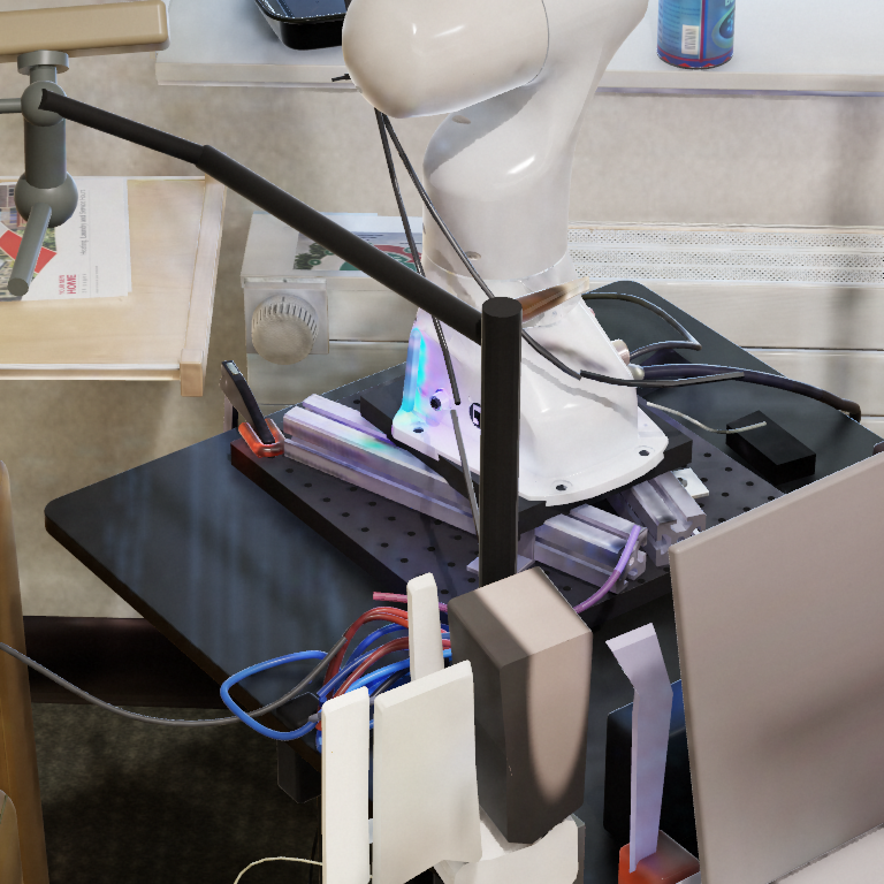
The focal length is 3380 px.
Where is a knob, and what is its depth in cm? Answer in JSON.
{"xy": [280, 342], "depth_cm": 320.3}
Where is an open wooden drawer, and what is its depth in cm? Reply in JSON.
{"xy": [117, 330], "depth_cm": 296.0}
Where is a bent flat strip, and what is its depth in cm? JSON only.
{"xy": [652, 719], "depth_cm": 212.8}
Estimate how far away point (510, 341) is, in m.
2.064
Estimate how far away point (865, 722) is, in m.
2.114
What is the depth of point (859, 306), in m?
3.208
